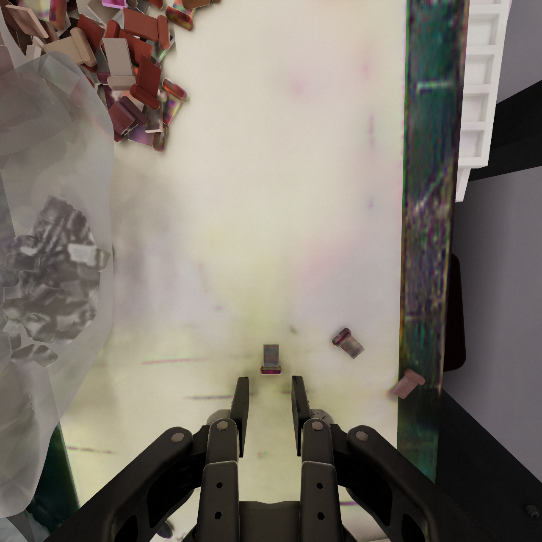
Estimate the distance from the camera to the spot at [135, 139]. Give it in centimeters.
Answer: 13.9 centimeters
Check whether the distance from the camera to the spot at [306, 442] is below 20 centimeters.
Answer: yes
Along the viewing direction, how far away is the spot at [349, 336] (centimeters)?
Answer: 16.0 centimeters
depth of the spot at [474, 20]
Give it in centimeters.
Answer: 48.5 centimeters
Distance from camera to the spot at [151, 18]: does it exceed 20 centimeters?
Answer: no
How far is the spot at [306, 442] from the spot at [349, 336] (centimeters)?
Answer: 7.1 centimeters
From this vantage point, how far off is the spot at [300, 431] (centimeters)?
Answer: 12.1 centimeters
